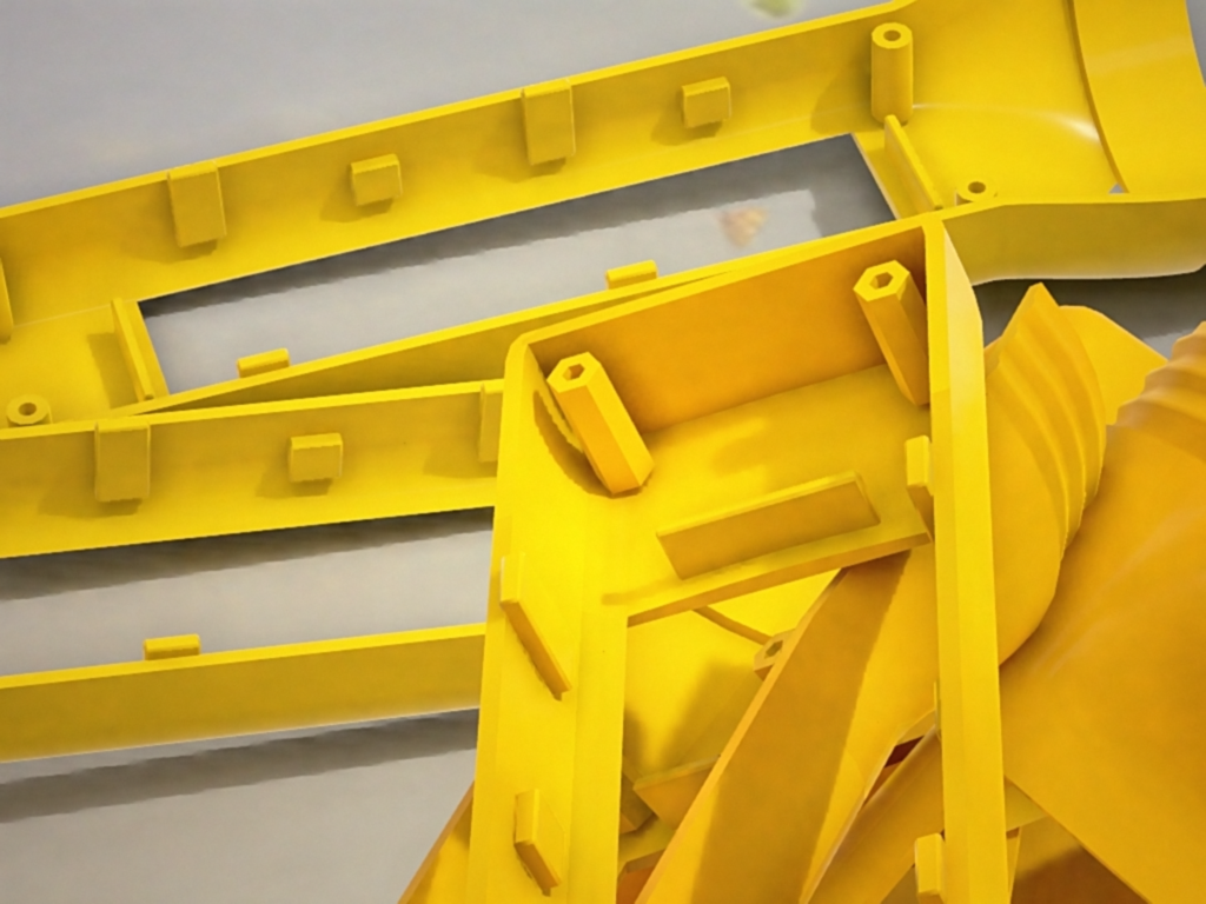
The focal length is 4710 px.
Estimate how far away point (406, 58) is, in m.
0.61
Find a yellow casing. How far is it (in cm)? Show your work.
Location: (746, 416)
Opposite edges: (491, 557), (992, 557)
Size in pixels = 992 - 491 = 501 px
Physical size ~ 4.1 cm
Distance = focal length * physical size / size in pixels = 4710 * 4.1 / 501 = 38.5 cm
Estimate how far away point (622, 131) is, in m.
0.58
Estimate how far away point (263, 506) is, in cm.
53.7
